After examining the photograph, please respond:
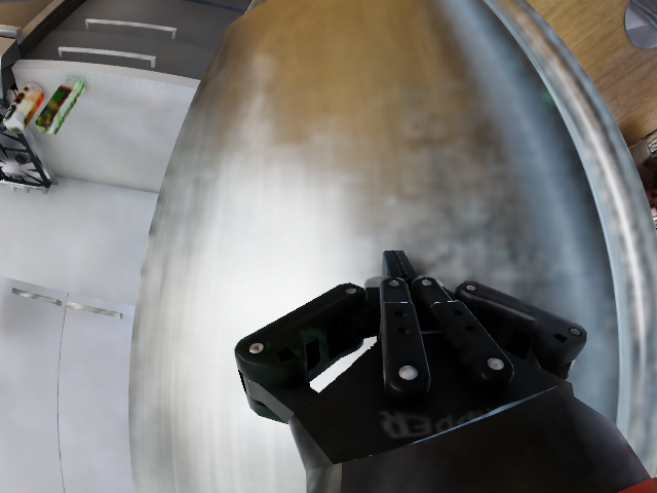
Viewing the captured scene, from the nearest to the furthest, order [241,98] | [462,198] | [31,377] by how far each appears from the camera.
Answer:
[462,198] → [241,98] → [31,377]

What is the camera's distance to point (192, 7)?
801 millimetres

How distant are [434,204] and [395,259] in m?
0.05

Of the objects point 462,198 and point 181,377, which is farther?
point 181,377

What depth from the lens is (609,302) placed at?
0.382 ft

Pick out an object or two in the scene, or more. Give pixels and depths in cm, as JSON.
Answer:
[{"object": "green carton", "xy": [68, 90], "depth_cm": 52.9}]

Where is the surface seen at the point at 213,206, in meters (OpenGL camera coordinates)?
(-0.110, 0.038, -0.278)

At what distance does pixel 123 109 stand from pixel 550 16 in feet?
6.38

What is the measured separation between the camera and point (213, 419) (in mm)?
198

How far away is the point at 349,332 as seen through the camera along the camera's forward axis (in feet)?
0.40

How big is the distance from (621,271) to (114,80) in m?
0.97

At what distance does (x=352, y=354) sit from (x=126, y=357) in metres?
0.79

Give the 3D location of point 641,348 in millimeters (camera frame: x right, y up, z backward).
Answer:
(125, -40, -73)

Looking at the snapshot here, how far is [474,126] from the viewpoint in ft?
0.61

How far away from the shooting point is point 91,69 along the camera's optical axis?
0.55 m

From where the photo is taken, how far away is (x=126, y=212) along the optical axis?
1053 millimetres

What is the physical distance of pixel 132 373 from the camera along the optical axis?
27.1 centimetres

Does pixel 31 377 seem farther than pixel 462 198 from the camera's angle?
Yes
